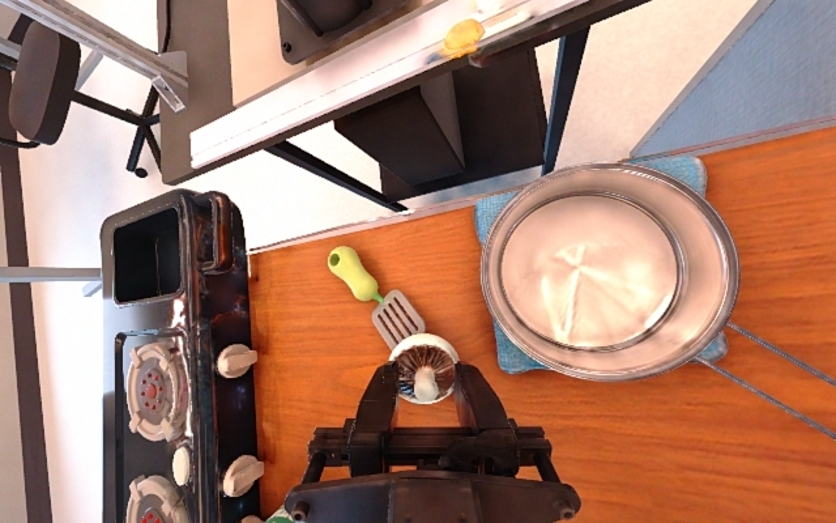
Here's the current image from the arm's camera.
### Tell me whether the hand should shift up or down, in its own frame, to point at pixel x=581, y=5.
up

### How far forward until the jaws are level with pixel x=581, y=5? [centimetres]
6.1cm

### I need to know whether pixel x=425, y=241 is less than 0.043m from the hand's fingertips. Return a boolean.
false

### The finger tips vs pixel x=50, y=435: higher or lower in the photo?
higher

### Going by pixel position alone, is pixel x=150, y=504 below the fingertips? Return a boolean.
true

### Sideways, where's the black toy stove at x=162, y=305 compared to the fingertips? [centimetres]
left by 22.5cm

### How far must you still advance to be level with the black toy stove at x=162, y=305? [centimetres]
8.0cm

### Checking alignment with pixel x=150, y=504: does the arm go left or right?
left

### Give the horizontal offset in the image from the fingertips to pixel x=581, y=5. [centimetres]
right by 9.6cm

